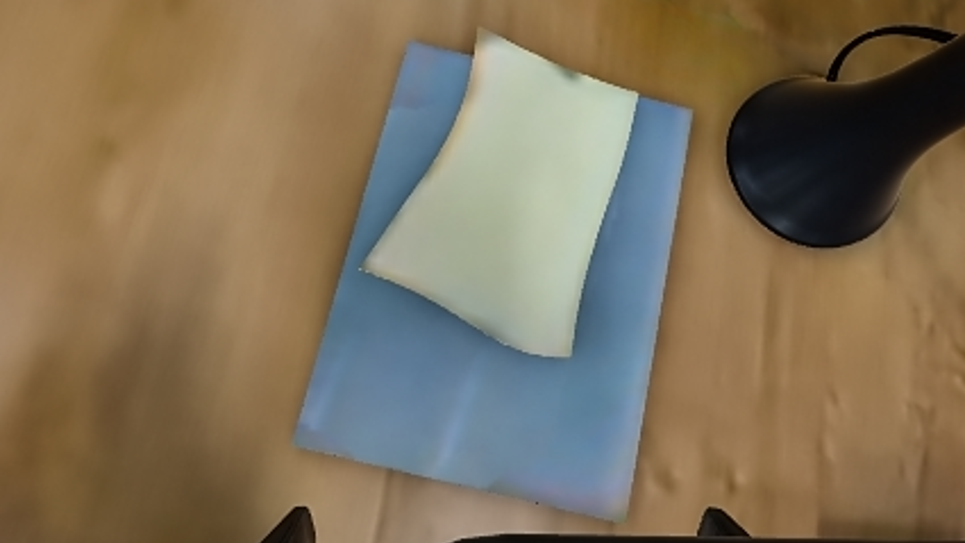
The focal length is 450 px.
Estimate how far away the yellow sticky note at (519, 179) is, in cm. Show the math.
Physical size: about 14.2 cm
Edges: (462, 317), (566, 68)
Size in the image = sqrt((566 - 462)^2 + (317 - 68)^2) = 270 px
Depth = focal length * physical size / size in the image = 450 * 14.2 / 270 = 23.7 cm
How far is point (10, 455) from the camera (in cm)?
21.7
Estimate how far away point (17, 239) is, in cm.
23.3
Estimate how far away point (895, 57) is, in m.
0.275
